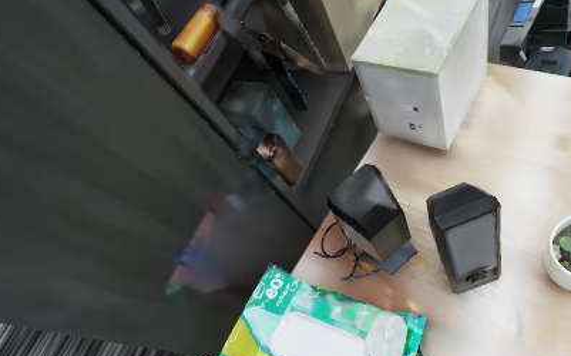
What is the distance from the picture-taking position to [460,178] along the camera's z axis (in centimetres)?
50.3

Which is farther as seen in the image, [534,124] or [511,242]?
[534,124]

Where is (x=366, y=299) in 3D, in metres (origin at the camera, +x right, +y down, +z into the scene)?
(0.115, 0.166, 0.474)

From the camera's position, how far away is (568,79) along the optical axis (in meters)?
0.506

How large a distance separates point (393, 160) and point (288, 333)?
306 millimetres

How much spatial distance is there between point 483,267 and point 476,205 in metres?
0.113

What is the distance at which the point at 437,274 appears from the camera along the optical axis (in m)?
0.447

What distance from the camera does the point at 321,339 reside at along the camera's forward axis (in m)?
0.439

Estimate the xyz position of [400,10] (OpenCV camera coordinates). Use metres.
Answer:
(0.160, -0.216, 0.508)

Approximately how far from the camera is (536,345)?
13.83 inches

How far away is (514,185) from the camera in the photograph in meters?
0.461

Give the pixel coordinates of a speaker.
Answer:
(462, 249)

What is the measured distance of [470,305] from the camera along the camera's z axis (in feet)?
1.336

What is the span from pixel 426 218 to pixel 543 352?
8.69 inches

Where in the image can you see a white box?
(412,51)

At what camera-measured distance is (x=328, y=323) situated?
453 mm

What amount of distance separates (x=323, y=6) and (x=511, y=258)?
0.753m
